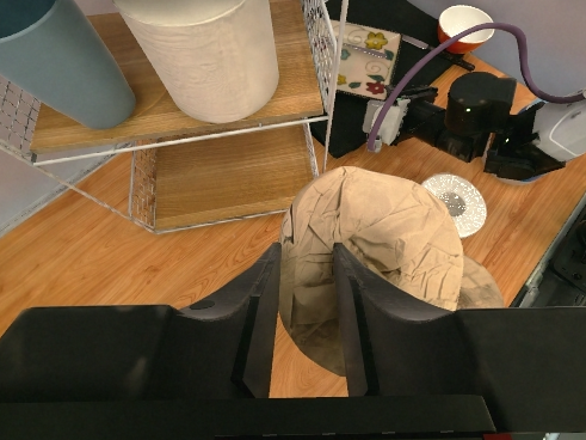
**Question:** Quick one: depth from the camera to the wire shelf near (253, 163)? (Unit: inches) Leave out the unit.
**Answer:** 20.8

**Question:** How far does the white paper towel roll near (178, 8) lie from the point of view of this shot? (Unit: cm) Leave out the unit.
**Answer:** 17.9

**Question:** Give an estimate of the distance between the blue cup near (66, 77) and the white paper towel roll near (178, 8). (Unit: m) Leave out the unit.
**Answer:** 0.102

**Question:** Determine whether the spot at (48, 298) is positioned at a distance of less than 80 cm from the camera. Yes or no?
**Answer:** Yes

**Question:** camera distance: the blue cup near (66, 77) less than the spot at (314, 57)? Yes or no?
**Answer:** Yes

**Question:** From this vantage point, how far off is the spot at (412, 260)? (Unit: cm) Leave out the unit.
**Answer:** 14.2

